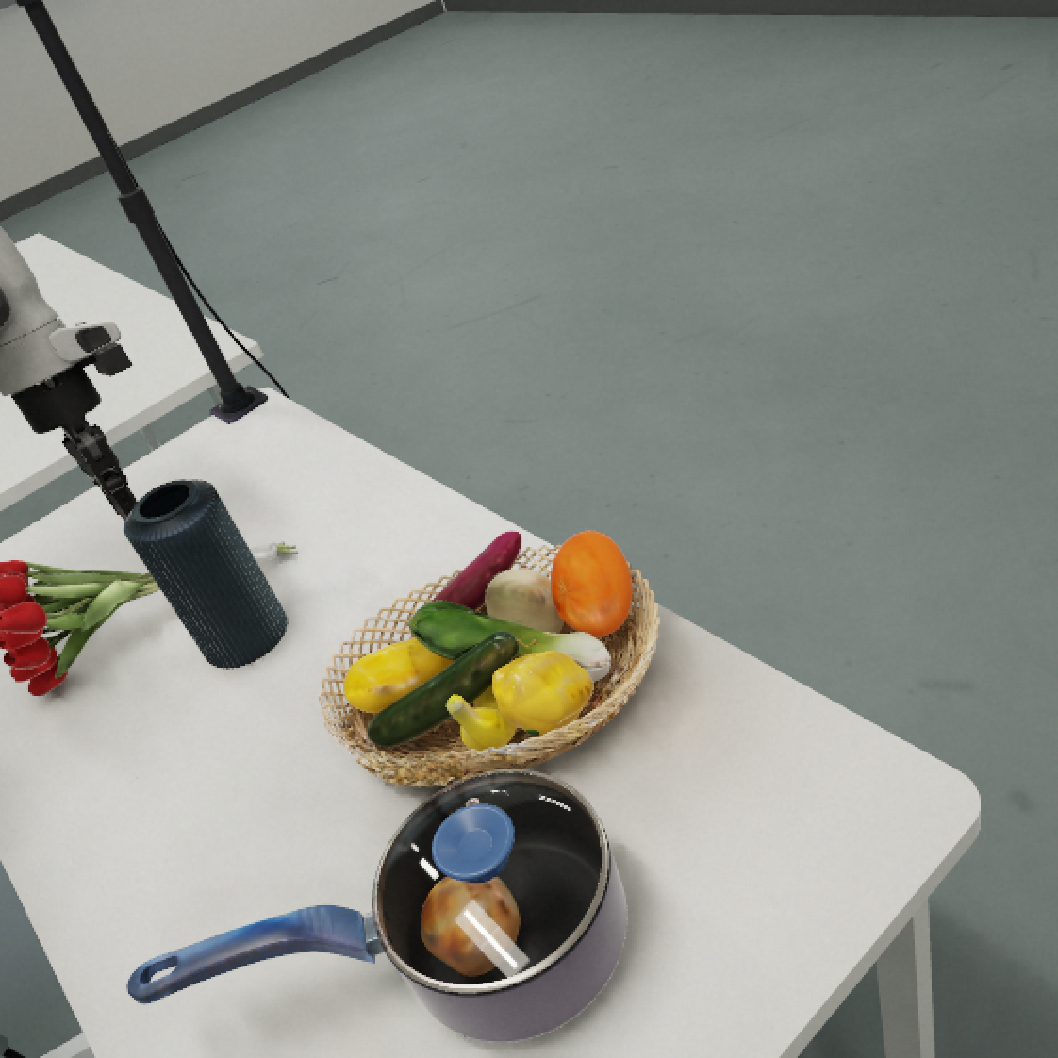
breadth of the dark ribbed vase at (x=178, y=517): 9.4 cm
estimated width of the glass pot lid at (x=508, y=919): 17.0 cm
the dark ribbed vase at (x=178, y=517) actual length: 20.6 cm
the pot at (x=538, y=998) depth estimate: 67.4 cm
